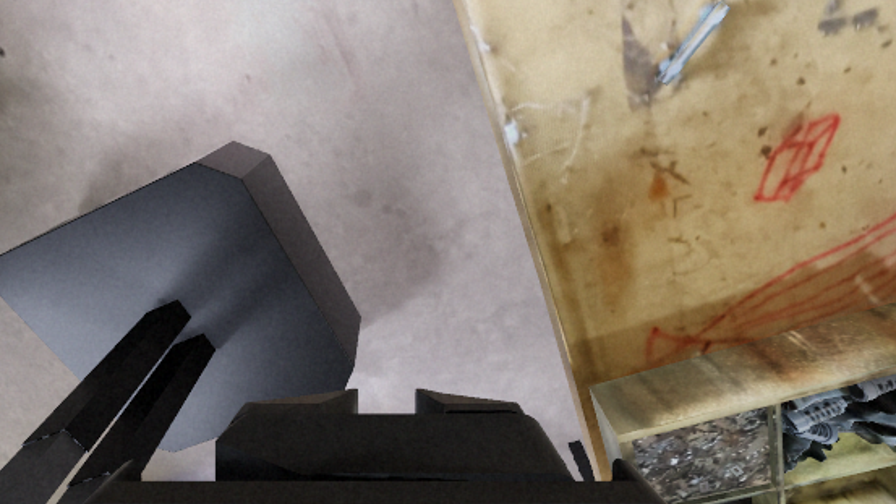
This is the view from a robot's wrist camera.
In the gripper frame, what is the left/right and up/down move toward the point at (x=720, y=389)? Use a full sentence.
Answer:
The alignment correction needed for the point at (x=720, y=389) in the gripper's own frame is 18.9 centimeters right and 2.6 centimeters down.
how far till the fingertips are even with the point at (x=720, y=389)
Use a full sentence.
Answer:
For the fingertips to be even with the point at (x=720, y=389), the arm must advance 7.3 centimeters.
